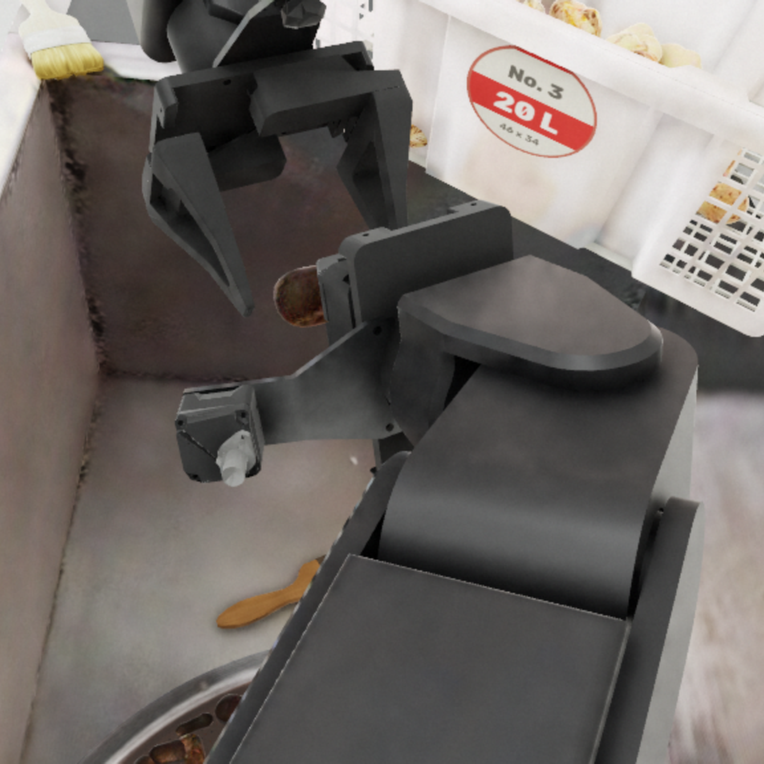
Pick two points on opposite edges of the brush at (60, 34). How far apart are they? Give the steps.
True size ≈ 5.2 cm
Edge pixels: (25, 49), (81, 27)
Size in pixels = √((81 - 25)² + (49 - 27)²) = 60 px
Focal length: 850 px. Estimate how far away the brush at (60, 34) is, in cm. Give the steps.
Distance = focal length × true size / size in pixels = 850 × 5.2 / 60 = 73.7 cm
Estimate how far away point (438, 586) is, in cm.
17.6
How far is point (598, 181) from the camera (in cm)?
57.5
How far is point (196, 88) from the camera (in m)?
0.370
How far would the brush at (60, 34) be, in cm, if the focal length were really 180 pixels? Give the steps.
Distance = focal length × true size / size in pixels = 180 × 5.2 / 60 = 15.6 cm
